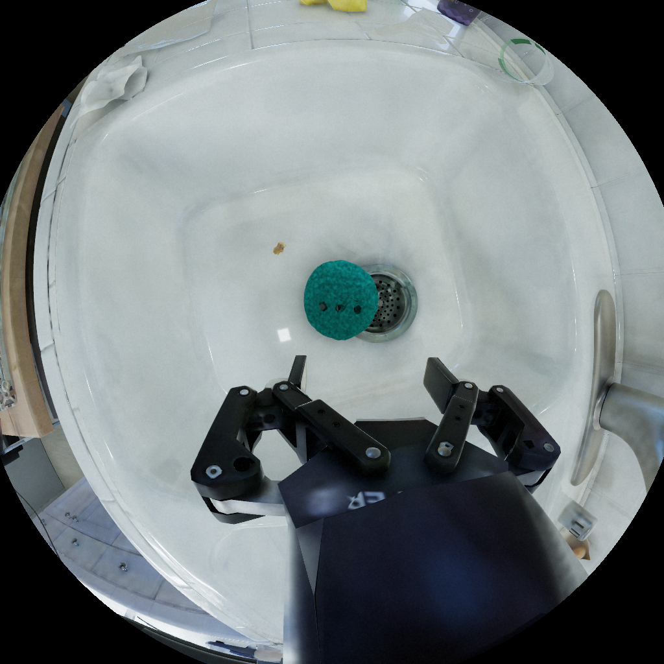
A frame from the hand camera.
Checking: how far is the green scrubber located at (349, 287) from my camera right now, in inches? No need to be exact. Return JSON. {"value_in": 11}
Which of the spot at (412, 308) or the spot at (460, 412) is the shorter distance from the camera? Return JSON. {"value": "spot at (460, 412)"}
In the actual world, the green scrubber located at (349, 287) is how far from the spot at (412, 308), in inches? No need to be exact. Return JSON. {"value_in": 4}
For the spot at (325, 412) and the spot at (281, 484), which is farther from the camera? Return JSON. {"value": "spot at (325, 412)"}
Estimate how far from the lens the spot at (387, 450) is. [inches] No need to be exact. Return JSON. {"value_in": 3}
